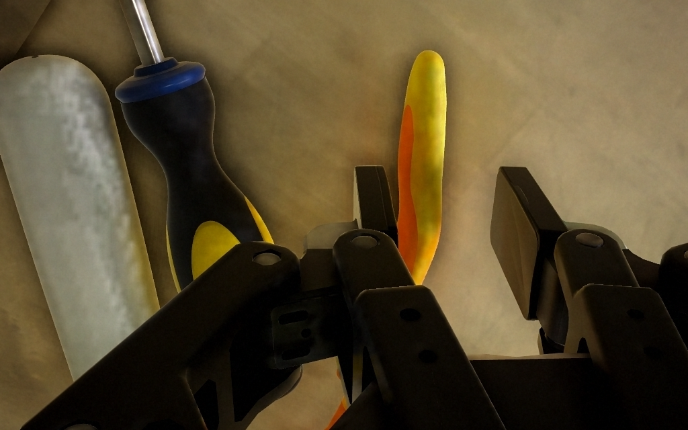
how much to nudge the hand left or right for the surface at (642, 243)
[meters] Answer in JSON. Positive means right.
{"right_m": 0.067}
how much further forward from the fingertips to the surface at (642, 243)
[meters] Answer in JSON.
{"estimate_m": 0.020}
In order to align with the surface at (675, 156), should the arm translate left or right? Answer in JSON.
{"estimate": "right"}
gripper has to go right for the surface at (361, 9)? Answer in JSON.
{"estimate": false}
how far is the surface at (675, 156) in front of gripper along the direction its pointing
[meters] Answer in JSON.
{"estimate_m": 0.021}
